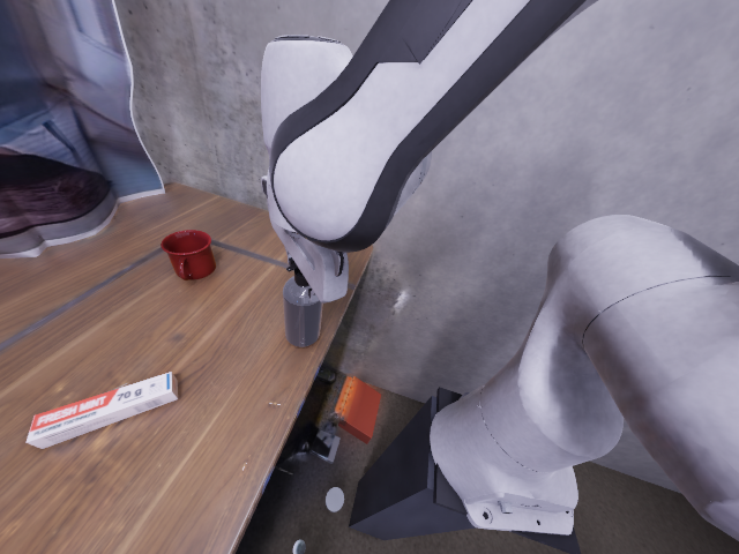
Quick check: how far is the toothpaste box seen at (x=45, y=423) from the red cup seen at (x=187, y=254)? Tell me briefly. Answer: Around 30.6 cm.
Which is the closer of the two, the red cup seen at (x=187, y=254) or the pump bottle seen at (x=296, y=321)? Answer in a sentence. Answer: The pump bottle sits closer.
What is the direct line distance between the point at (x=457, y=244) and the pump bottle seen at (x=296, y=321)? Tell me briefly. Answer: Estimated: 53.8 cm.
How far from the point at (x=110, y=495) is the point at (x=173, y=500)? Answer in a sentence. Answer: I'd say 7.3 cm.
